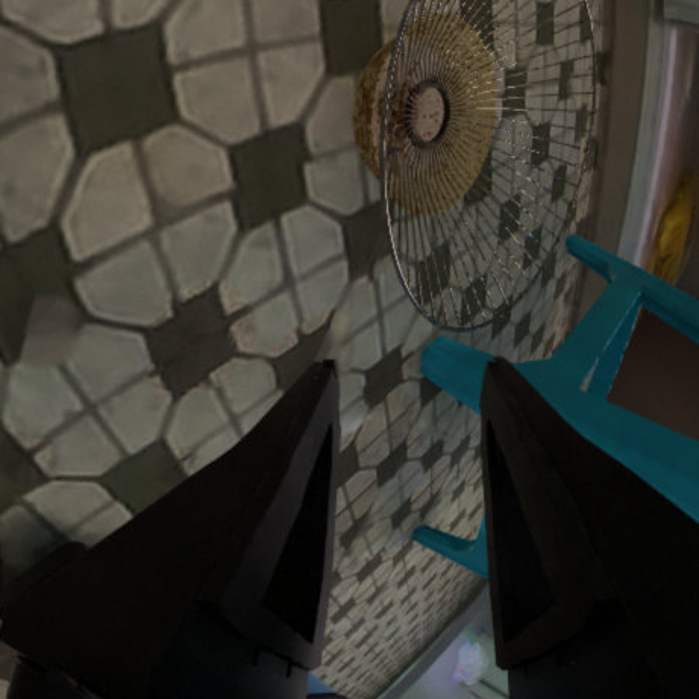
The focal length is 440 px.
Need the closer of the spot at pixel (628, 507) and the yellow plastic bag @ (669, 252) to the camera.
The spot at pixel (628, 507)
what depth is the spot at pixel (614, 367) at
57.0 centimetres
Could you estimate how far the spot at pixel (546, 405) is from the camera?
7.0 centimetres
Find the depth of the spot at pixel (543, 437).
6.1 centimetres
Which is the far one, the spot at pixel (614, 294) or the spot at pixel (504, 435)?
The spot at pixel (614, 294)
